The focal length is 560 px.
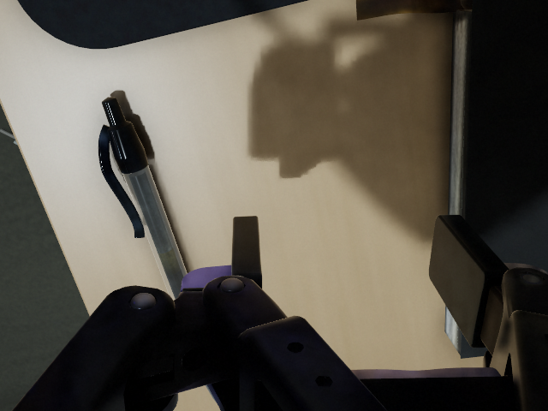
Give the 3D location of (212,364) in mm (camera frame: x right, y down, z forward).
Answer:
(-13, 34, 121)

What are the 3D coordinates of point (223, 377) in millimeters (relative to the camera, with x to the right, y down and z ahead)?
(-11, 38, 124)

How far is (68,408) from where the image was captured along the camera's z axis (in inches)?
3.39

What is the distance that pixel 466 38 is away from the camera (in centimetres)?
19.0

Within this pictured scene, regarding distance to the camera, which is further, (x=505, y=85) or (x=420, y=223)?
(x=420, y=223)

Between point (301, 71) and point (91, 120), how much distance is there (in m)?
0.08

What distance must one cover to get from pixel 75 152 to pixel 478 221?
15.2 cm

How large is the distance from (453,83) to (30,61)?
15.0 centimetres

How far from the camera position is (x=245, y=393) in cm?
10.3

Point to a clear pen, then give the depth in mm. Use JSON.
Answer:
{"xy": [168, 262], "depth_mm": 218}

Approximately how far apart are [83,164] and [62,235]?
3.2 centimetres

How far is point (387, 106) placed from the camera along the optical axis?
0.21 m

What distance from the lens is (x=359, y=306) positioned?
9.58 inches

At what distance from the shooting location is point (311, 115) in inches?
8.25

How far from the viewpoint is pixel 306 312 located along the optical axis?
24.3 cm

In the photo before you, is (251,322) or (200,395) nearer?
(251,322)

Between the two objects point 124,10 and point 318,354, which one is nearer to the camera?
point 318,354

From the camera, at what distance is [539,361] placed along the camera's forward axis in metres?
0.09
